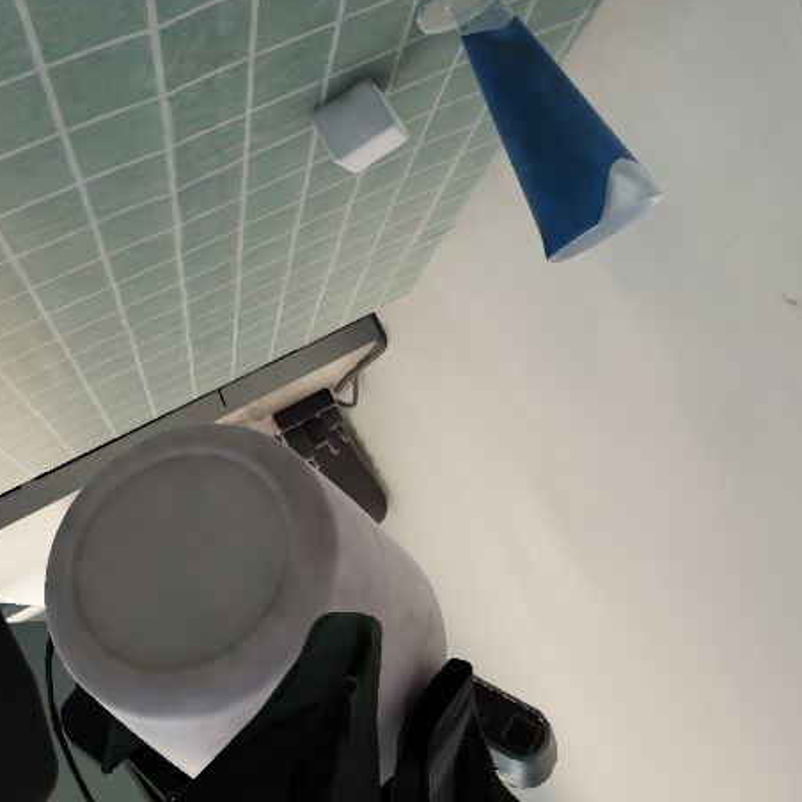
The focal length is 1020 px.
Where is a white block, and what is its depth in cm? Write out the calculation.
Pixel: (348, 119)
Edge pixels: (326, 148), (391, 106)
Size in pixels = √((391 − 326)² + (148 − 106)²) = 77 px
Real size ≈ 3.7 cm
Distance from the camera = focal length × real size ÷ size in pixels = 1020 × 3.7 ÷ 77 = 49.0 cm
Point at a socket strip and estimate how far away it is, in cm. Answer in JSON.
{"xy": [295, 419], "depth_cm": 128.8}
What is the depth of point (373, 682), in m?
0.106
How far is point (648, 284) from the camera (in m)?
0.634
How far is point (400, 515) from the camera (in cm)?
152.3
